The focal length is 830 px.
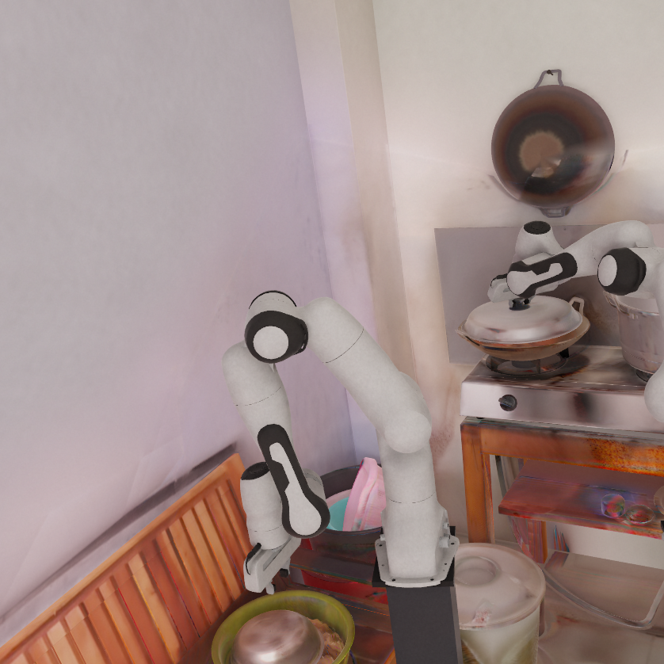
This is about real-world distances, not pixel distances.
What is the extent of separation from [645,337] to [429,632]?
0.92 meters

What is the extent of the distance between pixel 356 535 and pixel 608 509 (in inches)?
27.88

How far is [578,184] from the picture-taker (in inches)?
91.05

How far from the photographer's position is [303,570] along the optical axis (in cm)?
233.1

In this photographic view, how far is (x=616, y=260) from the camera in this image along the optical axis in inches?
69.68

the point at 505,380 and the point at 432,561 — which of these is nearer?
the point at 432,561

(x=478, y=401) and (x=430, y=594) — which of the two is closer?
(x=430, y=594)

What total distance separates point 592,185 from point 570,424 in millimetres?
669

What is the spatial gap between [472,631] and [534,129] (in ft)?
4.44

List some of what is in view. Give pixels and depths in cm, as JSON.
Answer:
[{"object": "dark wok", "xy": [567, 163], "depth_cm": 227.5}, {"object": "metal lid", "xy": [514, 327], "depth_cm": 229.3}, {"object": "steel bowl", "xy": [290, 635], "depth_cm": 191.2}]

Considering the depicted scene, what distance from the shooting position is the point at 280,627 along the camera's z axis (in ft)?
6.39

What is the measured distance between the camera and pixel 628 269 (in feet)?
5.75

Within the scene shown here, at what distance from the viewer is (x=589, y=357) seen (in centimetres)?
242.3

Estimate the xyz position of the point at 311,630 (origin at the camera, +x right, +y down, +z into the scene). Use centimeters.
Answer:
(-5.0, 70.7, 193.9)

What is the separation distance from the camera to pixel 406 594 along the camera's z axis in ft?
5.94

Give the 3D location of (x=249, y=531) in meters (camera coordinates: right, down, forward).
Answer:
(-0.179, 0.434, 1.784)

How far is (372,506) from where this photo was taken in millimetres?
2341

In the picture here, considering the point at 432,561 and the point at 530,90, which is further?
the point at 530,90
